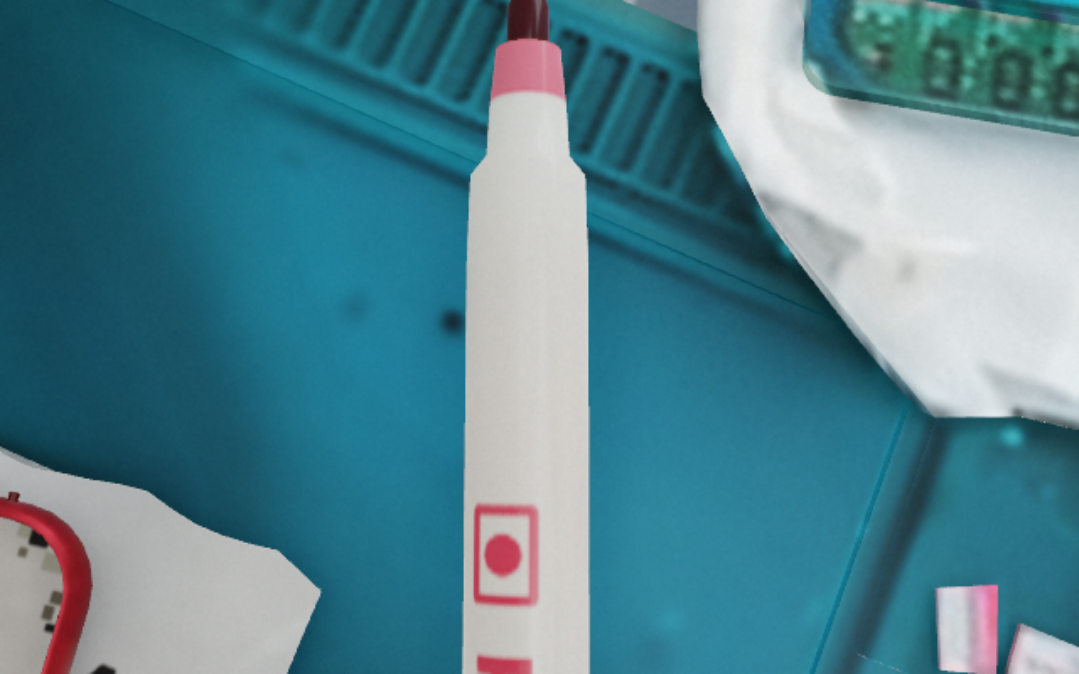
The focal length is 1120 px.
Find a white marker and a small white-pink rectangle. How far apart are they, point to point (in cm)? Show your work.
White marker: pixel (508, 228), depth ≈ 10.7 cm
Small white-pink rectangle: pixel (968, 654), depth ≈ 15.3 cm
Gap across the image ≈ 8.1 cm
Depth gap = 15.3 - 10.7 = 4.6 cm
Straight-line distance = √(gap across the image² + depth gap²) = √(8.1² + 4.6²) = 9.3 cm
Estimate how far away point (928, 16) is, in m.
0.16
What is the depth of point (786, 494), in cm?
15.8
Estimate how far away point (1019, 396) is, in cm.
15.0
